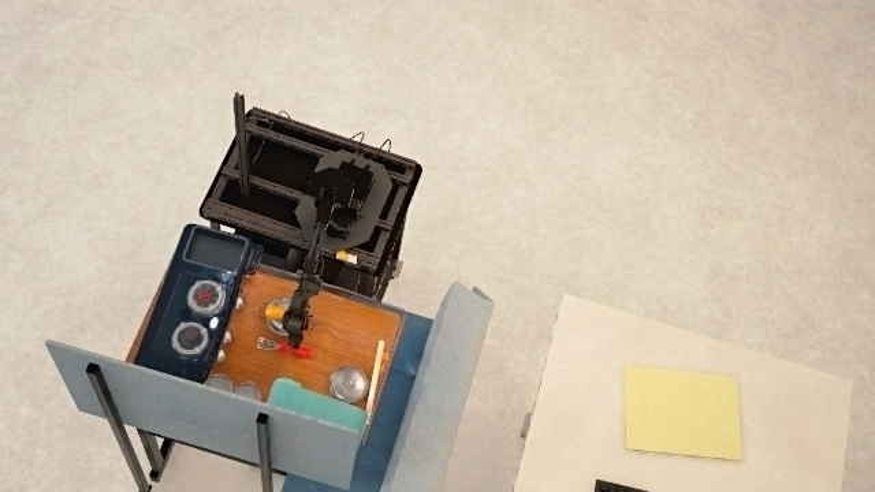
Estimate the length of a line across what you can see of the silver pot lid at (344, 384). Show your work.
Real size ≈ 9.6 cm
Endpoints: (328, 384), (368, 384)
Size in pixels = 368 − 328 = 40 px
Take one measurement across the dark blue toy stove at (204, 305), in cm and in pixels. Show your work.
Real size ≈ 18.4 cm
Endpoints: (160, 289), (232, 316)
Size in pixels = √((232 − 160)² + (316 − 289)²) = 77 px
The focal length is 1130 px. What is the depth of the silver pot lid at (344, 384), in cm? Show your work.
Distance from the camera = focal length × real size ÷ size in pixels = 1130 × 9.6 ÷ 40 = 271.2 cm
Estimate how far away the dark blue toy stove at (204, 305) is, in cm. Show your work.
Distance from the camera = focal length × real size ÷ size in pixels = 1130 × 18.4 ÷ 77 = 270.0 cm
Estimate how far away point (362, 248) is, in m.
2.886
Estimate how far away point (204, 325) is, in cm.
266.4
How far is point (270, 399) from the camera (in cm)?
249.7
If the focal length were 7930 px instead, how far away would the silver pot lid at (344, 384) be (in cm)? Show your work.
Distance from the camera = focal length × real size ÷ size in pixels = 7930 × 9.6 ÷ 40 = 1903.2 cm
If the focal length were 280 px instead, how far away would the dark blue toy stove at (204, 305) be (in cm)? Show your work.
Distance from the camera = focal length × real size ÷ size in pixels = 280 × 18.4 ÷ 77 = 66.9 cm
